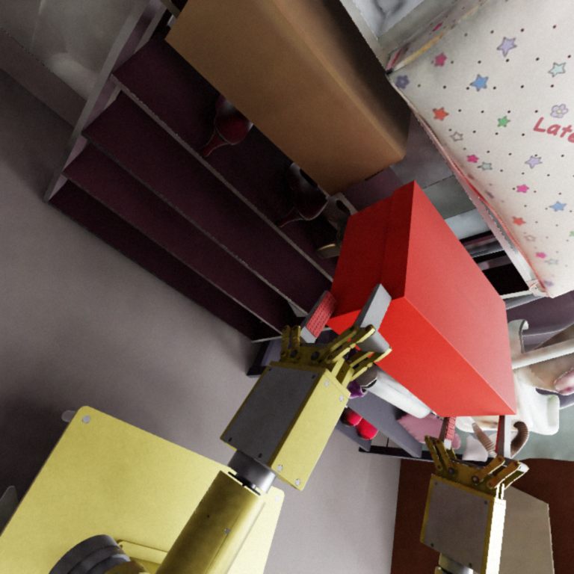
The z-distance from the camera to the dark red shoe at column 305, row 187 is 64.6 centimetres.
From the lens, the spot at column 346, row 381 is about 33.6 centimetres away.
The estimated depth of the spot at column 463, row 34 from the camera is 31.9 centimetres.
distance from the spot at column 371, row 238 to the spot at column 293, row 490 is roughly 103.8 centimetres
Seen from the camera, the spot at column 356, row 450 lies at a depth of 145.0 centimetres.
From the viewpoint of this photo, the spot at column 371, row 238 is 48.5 centimetres away.
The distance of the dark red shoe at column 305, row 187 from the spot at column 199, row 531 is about 52.7 centimetres.
